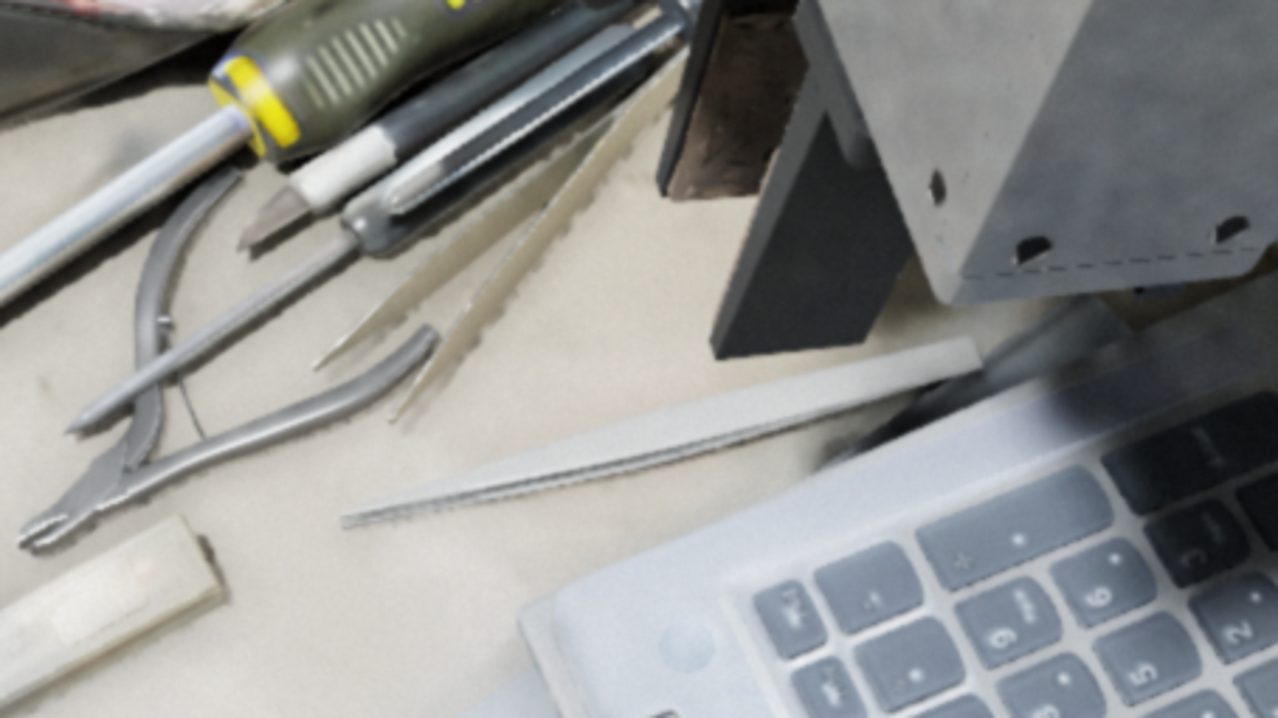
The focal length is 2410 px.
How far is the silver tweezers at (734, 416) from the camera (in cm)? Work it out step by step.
True span ≈ 12.0 cm
Opposite edges: (338, 515), (979, 355)
Span in pixels = sqrt((979 - 338)^2 + (515 - 355)^2) = 661 px
Depth = focal length * true span / span in pixels = 2410 * 12.0 / 661 = 43.8 cm
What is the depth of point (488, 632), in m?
0.423
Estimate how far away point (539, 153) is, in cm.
47.9
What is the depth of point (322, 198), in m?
0.463
